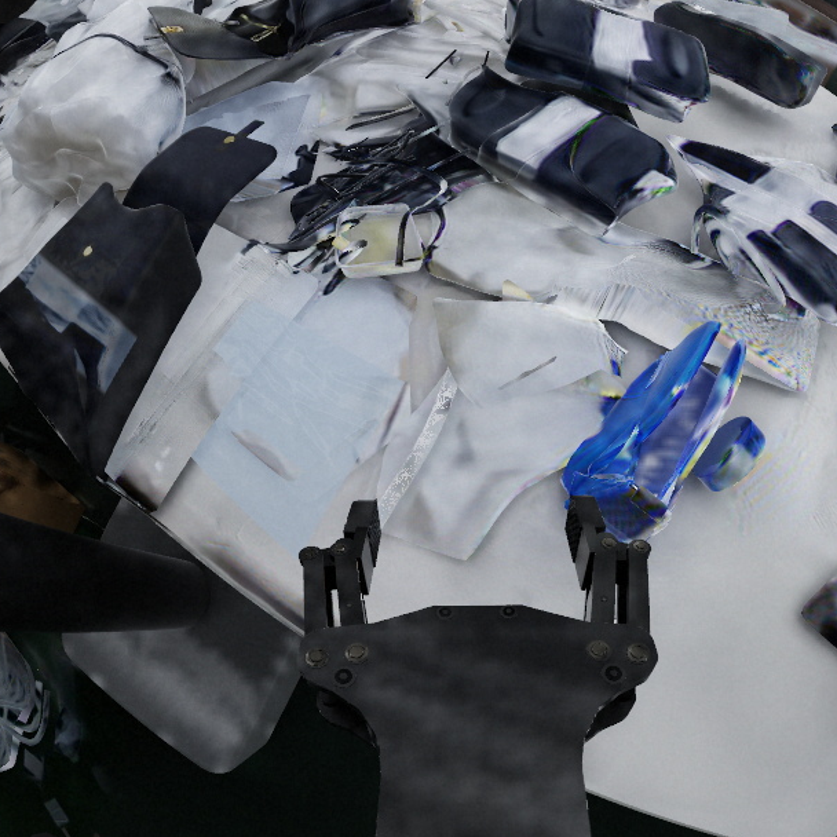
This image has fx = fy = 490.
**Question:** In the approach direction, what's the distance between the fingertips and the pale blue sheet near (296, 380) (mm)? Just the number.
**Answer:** 270

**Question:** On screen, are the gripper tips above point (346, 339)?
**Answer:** No.

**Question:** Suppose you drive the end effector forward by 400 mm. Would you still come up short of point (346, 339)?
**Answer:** No.

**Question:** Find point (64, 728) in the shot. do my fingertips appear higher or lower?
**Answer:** Higher.

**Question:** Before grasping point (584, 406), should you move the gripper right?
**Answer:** Yes.

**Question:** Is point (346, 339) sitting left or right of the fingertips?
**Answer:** left

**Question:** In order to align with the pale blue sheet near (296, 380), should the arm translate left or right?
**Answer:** left

